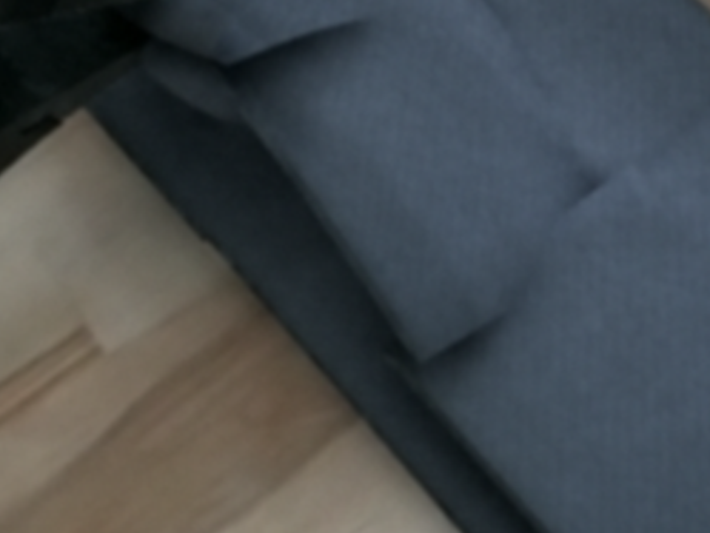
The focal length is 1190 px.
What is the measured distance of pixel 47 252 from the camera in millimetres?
322

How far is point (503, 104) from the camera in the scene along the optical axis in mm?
301

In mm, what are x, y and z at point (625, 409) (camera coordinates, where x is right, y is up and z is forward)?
(59, -31, 269)

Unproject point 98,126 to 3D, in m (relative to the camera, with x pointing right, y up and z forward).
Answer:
(-0.074, 0.040, 0.339)

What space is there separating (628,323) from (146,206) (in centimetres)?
13.2

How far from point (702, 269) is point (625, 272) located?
0.059ft

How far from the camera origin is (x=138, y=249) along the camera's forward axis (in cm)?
31.9

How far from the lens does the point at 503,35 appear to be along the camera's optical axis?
0.313 m

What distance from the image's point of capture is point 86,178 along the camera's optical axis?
0.332 meters

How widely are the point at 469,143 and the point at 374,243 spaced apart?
0.041 m

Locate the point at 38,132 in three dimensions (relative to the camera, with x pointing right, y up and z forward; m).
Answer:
(-0.065, 0.028, 0.241)

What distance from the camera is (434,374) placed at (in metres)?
0.270

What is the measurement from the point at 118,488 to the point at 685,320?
140 mm

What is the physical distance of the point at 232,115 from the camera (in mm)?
275

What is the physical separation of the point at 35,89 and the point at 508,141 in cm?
11.8

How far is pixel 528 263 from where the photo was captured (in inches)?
11.13

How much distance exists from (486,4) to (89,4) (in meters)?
0.126

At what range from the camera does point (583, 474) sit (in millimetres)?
262
